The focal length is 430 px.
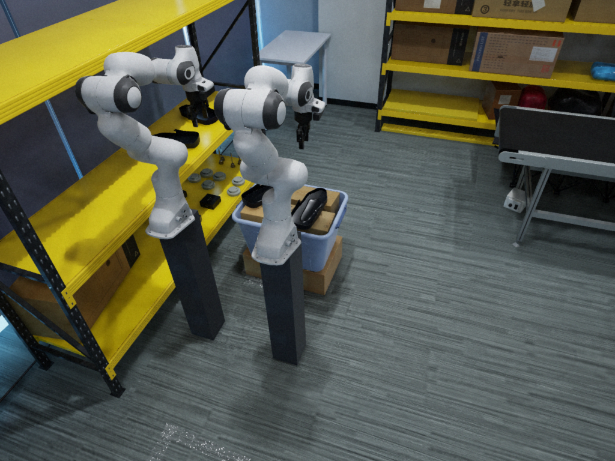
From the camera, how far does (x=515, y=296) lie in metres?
2.572

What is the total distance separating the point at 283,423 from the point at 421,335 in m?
0.890

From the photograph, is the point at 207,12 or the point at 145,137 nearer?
the point at 145,137

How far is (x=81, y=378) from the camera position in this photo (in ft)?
7.323

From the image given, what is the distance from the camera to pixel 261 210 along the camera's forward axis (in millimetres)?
2416

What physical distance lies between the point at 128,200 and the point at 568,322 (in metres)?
2.481

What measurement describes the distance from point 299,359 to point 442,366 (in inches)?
29.70

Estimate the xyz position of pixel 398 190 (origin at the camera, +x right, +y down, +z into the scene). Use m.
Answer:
(0.730, -0.320, 3.418)

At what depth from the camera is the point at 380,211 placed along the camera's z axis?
3221 mm

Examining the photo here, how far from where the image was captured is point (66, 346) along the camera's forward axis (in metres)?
2.109

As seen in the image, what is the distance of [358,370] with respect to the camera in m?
2.230

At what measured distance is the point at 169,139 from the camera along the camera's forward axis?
1.651 meters

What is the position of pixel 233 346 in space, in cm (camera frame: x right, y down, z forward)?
(-41.0, 64.0, 235.9)

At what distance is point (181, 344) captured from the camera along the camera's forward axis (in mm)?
2373

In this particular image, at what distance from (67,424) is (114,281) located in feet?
2.379

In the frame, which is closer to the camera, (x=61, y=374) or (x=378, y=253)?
(x=61, y=374)

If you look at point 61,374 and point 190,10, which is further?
point 61,374
